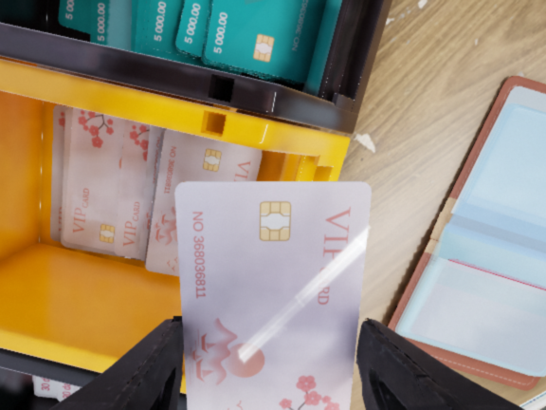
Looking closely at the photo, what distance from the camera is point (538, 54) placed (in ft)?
0.57

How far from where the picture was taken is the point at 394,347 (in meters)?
0.08

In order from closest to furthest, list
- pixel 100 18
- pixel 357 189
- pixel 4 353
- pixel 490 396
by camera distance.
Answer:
1. pixel 490 396
2. pixel 357 189
3. pixel 4 353
4. pixel 100 18

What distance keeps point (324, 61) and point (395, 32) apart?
6.2cm

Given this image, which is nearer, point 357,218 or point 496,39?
point 357,218

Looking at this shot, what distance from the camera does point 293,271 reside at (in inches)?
3.69

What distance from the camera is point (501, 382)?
0.722 feet

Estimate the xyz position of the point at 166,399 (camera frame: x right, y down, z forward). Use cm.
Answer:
(-2.9, 5.2, 8.3)

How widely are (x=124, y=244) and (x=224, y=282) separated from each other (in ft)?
0.42

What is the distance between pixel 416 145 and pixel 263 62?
9.7 centimetres

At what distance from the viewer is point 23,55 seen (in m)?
0.10

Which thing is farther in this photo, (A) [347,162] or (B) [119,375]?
(A) [347,162]

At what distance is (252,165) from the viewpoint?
176 mm

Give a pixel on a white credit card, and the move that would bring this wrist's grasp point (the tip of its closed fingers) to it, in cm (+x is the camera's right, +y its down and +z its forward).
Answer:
[246,240], offset (-0.6, -3.1, -1.0)

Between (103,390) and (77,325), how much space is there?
0.349ft

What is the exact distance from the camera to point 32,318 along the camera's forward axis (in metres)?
0.14

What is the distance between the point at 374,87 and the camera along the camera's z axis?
0.18 metres

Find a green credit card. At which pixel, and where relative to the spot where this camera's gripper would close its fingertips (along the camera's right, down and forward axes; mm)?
(193, 23), offset (-38, -131, 55)

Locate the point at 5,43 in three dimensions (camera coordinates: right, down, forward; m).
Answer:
(-0.089, -0.054, 0.099)
